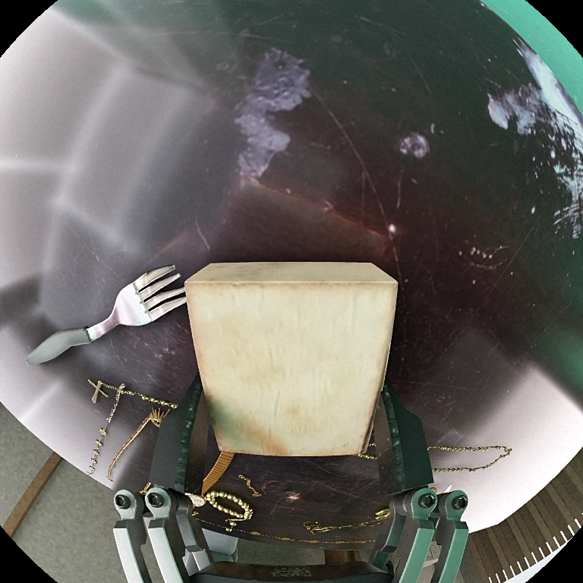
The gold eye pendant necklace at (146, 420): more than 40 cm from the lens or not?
no
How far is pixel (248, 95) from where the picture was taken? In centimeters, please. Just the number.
9.0
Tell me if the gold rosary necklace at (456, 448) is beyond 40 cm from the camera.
no
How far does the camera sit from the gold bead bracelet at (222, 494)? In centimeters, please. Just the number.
16.8
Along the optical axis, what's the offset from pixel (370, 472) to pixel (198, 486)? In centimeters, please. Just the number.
-9.3
